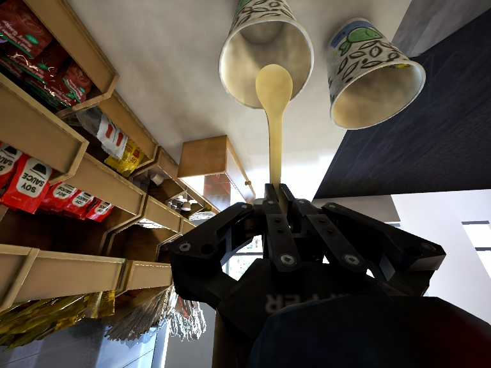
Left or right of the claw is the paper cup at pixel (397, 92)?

Pretty sure it's right.

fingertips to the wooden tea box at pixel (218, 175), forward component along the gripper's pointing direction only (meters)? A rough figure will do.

0.21 m.

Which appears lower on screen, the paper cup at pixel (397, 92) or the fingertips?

The fingertips are lower in the picture.

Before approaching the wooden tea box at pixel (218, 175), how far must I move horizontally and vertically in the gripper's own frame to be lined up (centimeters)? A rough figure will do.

To line the gripper up with the wooden tea box at pixel (218, 175) in its own frame, it should move 8 cm to the left and 5 cm down.

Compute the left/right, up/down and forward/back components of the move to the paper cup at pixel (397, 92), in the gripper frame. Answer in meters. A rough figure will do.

You'd move 0.15 m to the right, 0.09 m up and 0.08 m forward.

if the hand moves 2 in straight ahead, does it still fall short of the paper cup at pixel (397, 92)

Yes.

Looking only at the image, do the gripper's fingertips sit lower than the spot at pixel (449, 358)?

No.

